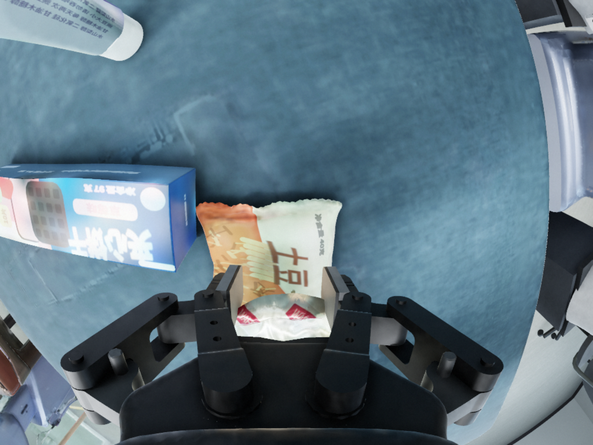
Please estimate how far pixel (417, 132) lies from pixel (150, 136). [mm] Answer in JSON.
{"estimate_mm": 190}
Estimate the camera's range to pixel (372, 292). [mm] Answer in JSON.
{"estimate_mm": 224}
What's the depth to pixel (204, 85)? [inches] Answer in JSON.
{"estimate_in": 6.2}
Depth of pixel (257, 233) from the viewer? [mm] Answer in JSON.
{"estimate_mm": 179}
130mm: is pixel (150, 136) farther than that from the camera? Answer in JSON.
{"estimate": true}
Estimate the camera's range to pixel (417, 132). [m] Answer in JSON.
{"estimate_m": 0.176}
